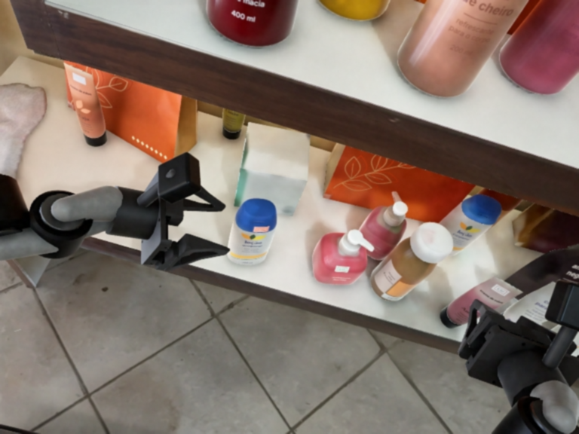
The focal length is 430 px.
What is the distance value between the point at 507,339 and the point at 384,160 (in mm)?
310

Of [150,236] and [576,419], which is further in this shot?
[150,236]

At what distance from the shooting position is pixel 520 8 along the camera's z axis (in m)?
0.285

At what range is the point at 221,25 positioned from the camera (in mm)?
317

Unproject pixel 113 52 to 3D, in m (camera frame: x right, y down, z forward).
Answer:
(-0.137, -0.129, 0.335)

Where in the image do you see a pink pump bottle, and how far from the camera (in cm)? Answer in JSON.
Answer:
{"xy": [336, 249], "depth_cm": 60.1}

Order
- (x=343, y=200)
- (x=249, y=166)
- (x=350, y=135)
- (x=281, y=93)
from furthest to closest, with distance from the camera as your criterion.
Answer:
(x=343, y=200)
(x=249, y=166)
(x=350, y=135)
(x=281, y=93)

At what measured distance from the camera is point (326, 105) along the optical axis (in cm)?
33.6

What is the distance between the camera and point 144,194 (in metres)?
0.474

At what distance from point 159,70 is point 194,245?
21.5 cm

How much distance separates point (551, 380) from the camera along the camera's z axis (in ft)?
1.318

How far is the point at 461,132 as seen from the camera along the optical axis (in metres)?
0.332

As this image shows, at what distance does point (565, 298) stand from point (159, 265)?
43.1 centimetres

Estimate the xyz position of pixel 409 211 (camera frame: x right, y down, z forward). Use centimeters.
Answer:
(20.6, -1.0, 73.5)

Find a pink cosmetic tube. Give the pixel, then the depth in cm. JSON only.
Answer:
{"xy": [493, 291], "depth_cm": 56.3}

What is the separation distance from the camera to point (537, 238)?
74.7 cm

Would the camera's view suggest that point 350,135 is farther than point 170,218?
No

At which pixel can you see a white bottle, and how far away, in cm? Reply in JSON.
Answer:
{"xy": [258, 215], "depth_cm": 52.9}

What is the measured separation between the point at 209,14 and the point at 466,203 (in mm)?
463

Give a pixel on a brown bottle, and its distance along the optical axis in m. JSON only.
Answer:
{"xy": [392, 283], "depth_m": 0.613}

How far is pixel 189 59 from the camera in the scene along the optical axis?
0.326m

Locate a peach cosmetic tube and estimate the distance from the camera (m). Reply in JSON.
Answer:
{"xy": [93, 112], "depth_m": 0.628}
